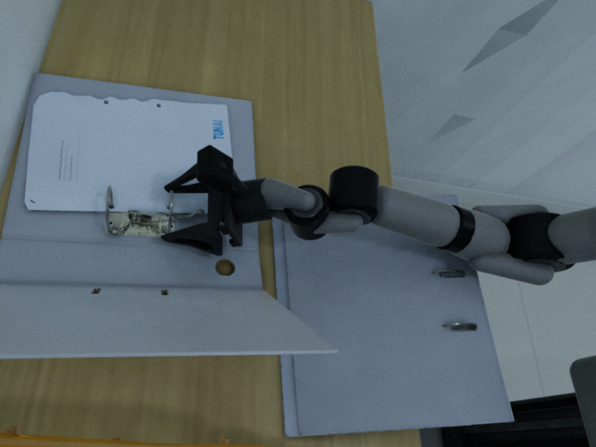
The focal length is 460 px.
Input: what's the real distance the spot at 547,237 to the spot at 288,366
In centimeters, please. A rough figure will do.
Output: 38
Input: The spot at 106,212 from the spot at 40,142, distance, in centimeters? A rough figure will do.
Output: 18
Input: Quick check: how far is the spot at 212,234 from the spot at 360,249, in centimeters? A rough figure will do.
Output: 24
